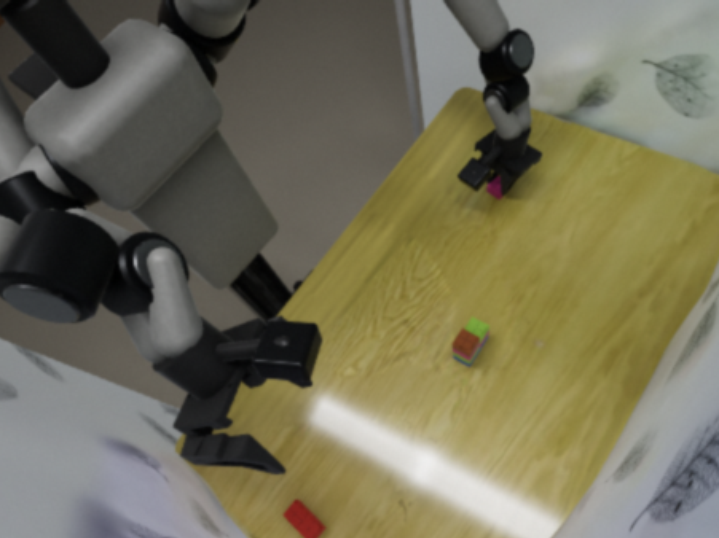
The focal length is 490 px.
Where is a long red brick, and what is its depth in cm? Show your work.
Location: (297, 510)
Edge pixels: (288, 506), (318, 536)
Apparent size = sqrt((318 - 288)^2 + (536 - 506)^2) = 42 px
True size: about 6.6 cm
Distance from the camera = focal length * true size / apparent size = 490 * 6.6 / 42 = 77.0 cm
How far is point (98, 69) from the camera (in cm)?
52.9
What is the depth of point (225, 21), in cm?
53.5
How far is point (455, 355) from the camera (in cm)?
82.7
